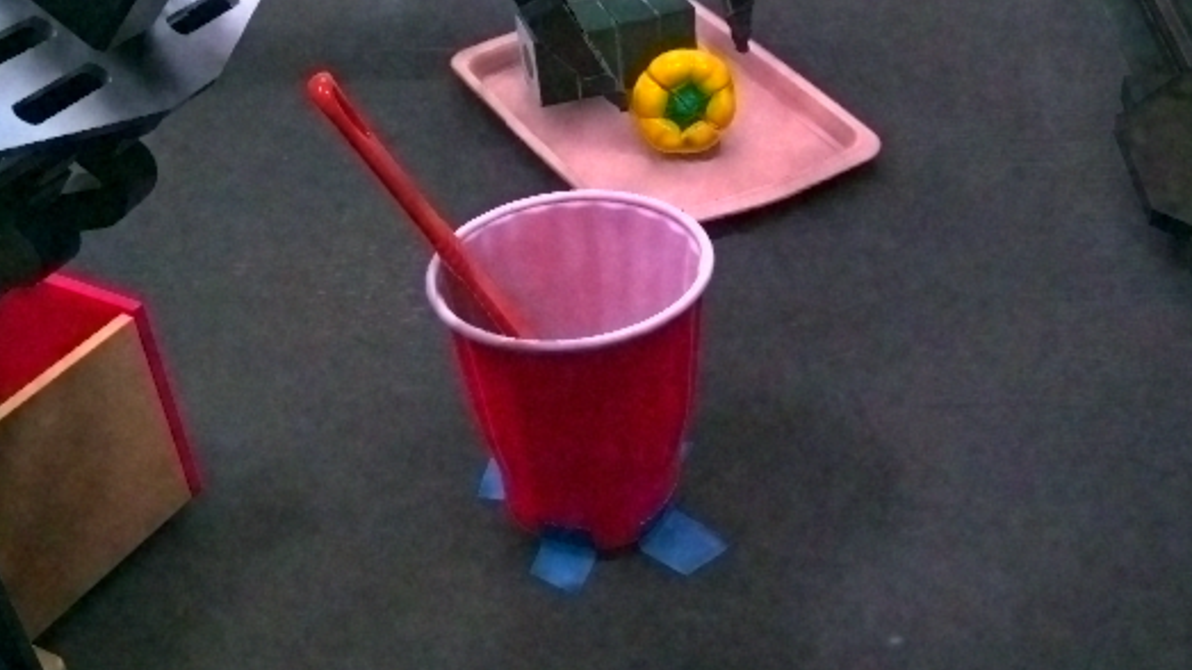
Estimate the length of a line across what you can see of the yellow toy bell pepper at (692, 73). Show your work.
Actual size ~ 4.4 cm
Endpoints: (667, 52), (735, 108)
Size in the image = sqrt((735 - 667)**2 + (108 - 52)**2) = 88 px
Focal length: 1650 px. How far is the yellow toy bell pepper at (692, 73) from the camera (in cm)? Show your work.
Depth = focal length * actual size / size in the image = 1650 * 4.4 / 88 = 82.5 cm
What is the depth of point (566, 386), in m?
0.556
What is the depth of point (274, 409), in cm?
69.5
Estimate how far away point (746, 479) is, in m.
0.657
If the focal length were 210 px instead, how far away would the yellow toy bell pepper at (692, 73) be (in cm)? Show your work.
Depth = focal length * actual size / size in the image = 210 * 4.4 / 88 = 10.5 cm
